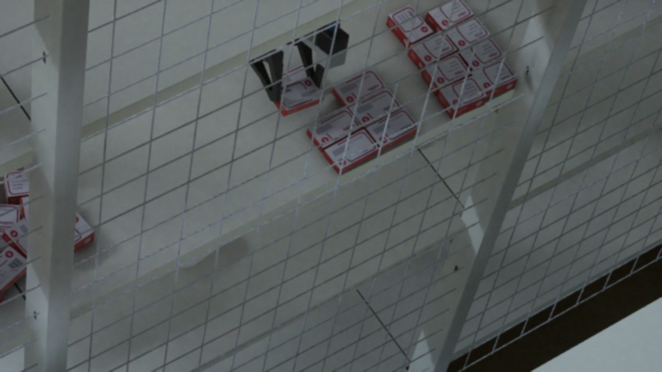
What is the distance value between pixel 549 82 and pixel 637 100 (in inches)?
21.89

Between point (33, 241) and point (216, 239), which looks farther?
point (216, 239)

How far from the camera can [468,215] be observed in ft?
10.753

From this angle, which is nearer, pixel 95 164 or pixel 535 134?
pixel 95 164

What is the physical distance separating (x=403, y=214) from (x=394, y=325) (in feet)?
1.691

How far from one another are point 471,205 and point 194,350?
473 mm

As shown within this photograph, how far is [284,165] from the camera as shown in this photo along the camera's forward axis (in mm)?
2876

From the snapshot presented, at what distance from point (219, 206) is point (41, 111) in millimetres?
578

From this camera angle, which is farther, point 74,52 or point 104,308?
point 104,308

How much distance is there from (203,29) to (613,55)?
1.186 m

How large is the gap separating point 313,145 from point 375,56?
0.574ft

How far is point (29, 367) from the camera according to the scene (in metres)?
2.733

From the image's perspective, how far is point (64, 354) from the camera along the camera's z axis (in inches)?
106.79

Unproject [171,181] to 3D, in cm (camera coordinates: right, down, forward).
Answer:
(-20.8, -0.6, 284.0)

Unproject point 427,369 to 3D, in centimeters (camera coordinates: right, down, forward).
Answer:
(16.1, 30.7, 364.9)

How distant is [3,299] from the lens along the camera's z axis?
2711mm

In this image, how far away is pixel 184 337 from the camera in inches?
123.27

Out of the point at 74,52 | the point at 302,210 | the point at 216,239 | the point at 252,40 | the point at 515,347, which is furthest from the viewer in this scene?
the point at 515,347

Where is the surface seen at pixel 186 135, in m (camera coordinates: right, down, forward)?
(-0.190, -0.067, 2.881)

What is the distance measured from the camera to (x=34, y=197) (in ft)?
8.008

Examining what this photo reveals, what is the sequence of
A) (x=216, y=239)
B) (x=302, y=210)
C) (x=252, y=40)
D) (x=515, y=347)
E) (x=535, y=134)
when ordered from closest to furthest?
(x=252, y=40) → (x=216, y=239) → (x=535, y=134) → (x=302, y=210) → (x=515, y=347)

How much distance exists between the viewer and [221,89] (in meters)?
2.927

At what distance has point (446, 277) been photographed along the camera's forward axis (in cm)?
343.5
